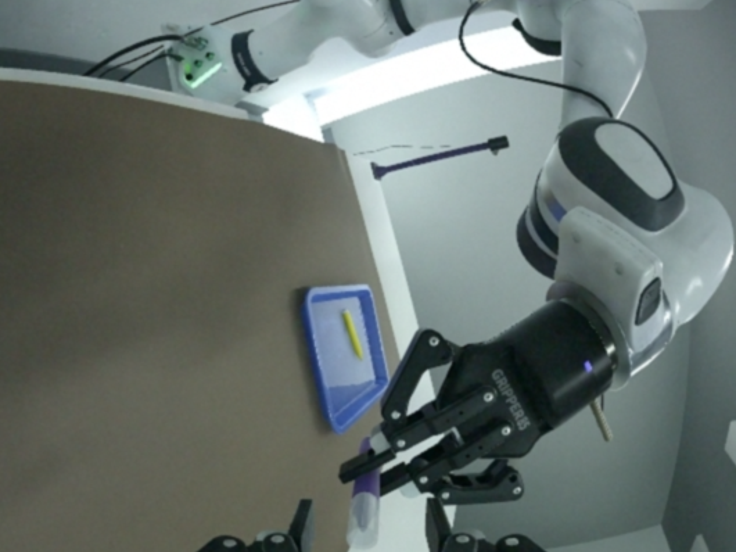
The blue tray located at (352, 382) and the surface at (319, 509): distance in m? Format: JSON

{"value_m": 0.289}

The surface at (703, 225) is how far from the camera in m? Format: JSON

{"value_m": 0.188}

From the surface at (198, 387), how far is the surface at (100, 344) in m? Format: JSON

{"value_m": 0.135}

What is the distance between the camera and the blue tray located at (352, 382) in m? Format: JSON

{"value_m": 0.759}

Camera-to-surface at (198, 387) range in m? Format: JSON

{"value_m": 0.380}

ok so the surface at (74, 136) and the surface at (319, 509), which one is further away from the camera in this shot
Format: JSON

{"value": "surface at (319, 509)"}

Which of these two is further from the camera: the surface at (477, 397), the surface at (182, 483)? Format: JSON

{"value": "surface at (182, 483)"}

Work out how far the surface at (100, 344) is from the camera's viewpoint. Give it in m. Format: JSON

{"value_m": 0.275}

